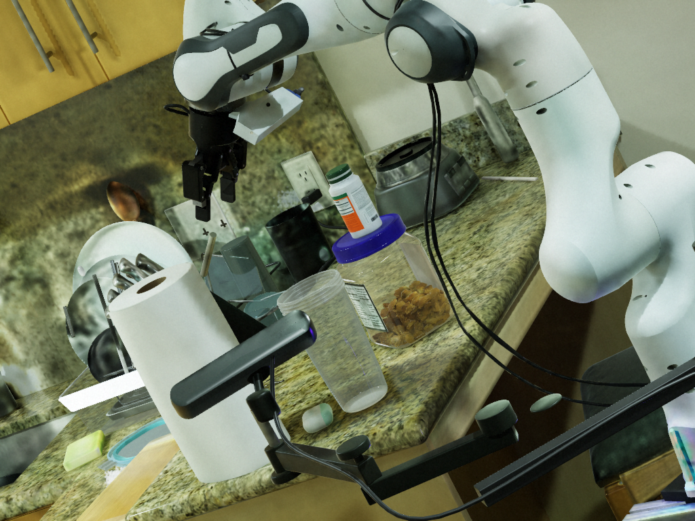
* **the small bottle at 365,220 z-depth:** 3.38 meters
* **the clear tall cup at 335,351 camera depth:** 3.18 meters
* **viewer distance to the grey long handled utensil at 505,148:** 4.13 meters
* **the surface at 584,60 depth estimate:** 2.73 meters
* **line length the small bottle at 365,220 to the grey long handled utensil at 505,148:** 0.81 meters
* **the clear tall cup at 335,351 distance from the surface at 668,481:** 0.73 meters
